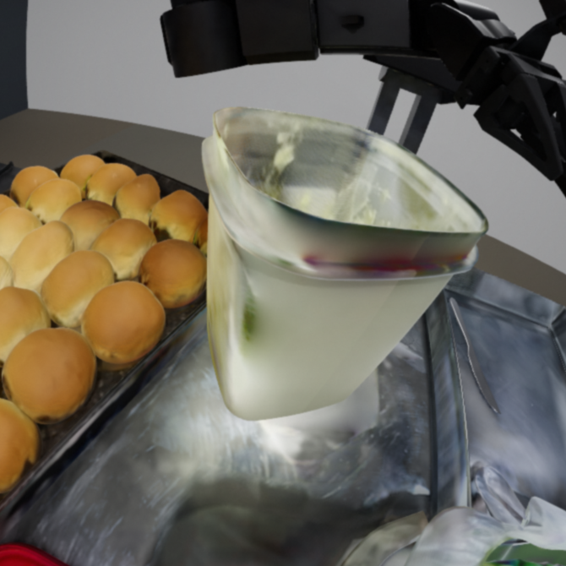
What's the z-distance of pixel 531,57 from the camera? about 17.9 cm
If I drew a straight line from pixel 531,57 to pixel 393,278, how long would it be? about 24.5 cm
Camera-wise, pixel 497,512 or pixel 393,278, which is closer? pixel 393,278
